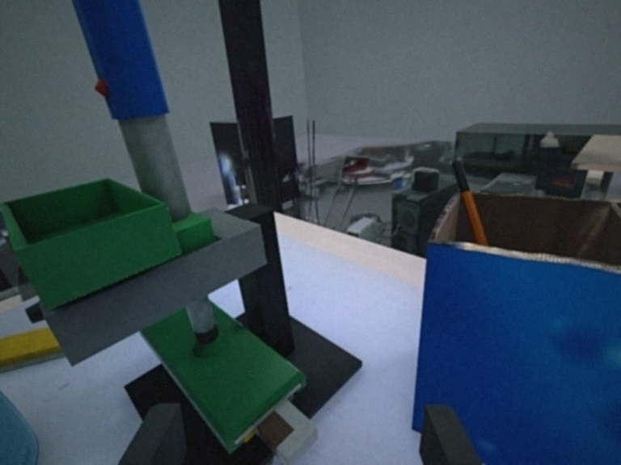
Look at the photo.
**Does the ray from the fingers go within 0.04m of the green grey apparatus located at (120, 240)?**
No

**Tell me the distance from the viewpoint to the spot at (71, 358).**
0.161m

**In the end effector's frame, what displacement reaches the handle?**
Left: 0.090m, then up: 0.116m, then forward: 0.111m

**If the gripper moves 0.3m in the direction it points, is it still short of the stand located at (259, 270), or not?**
No

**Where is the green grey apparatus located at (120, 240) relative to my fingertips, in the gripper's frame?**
Left: 0.086m, then up: 0.036m, then forward: 0.070m

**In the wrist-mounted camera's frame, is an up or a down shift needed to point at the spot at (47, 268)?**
Up

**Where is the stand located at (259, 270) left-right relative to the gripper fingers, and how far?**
Left: 0.039m

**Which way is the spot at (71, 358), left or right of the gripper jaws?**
Left

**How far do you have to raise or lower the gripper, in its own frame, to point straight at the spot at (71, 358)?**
Down: 0.025m

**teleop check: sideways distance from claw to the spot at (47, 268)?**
Left: 0.106m

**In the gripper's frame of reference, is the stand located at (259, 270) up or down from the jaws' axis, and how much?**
Down: 0.022m

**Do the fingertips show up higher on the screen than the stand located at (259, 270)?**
No

